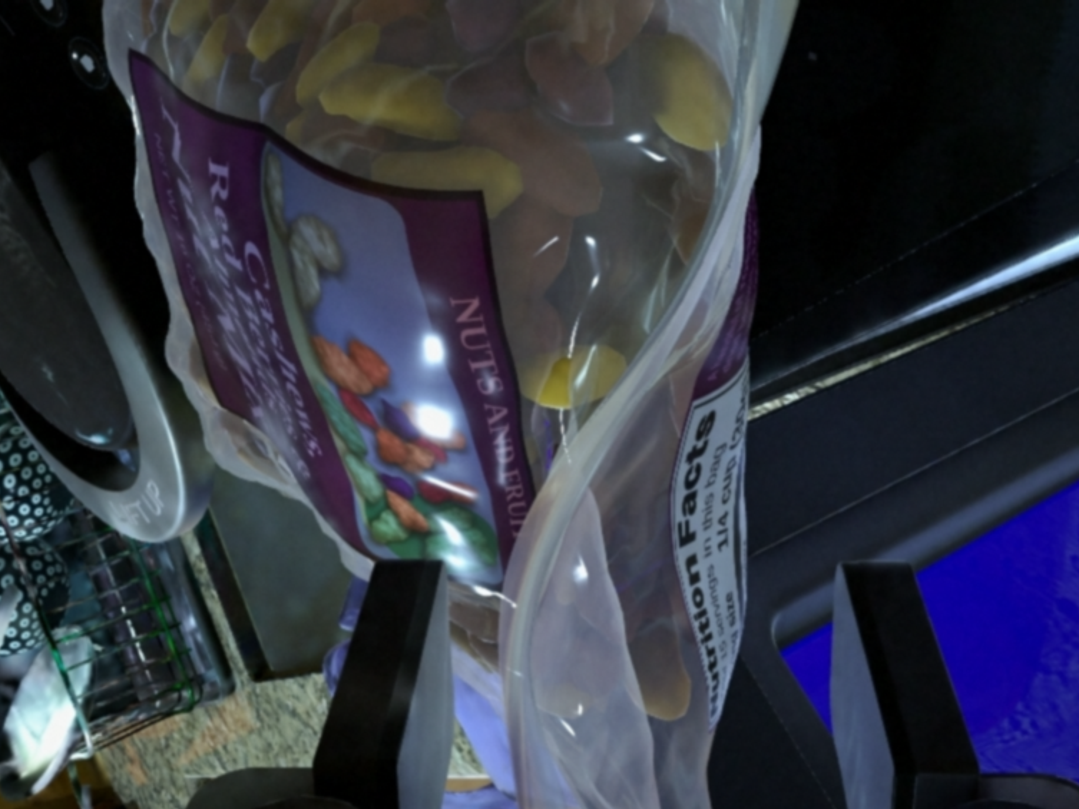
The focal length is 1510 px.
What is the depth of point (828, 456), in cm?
35.6
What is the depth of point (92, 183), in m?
0.42
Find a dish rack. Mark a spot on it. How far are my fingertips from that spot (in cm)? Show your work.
Where the fingertips would meet: at (646, 620), depth ≈ 16.2 cm
Dish rack: at (176, 632), depth ≈ 136.6 cm
Forward = object depth − fingertip depth = 136.6 − 16.2 = 120.4 cm
Right of the fingertips ≈ -41.6 cm
Down from the fingertips ≈ 17.7 cm
Straight-line distance = √(forward² + right² + down²) = √(120.4² + (-41.6)² + 17.7²) = 128.6 cm
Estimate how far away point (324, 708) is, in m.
1.17
